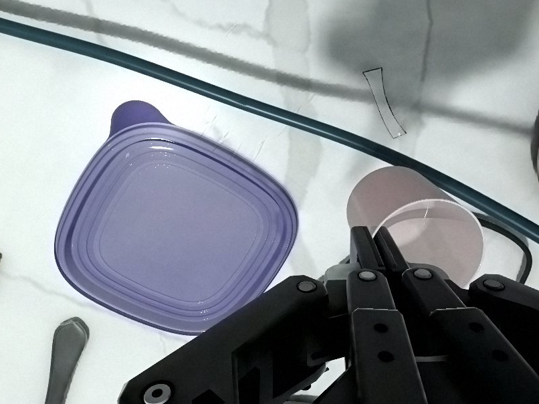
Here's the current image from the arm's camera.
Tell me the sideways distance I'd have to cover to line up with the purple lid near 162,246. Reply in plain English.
My estimate is 5.3 inches left.
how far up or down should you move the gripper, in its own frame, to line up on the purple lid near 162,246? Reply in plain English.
It's 3.0 inches down.
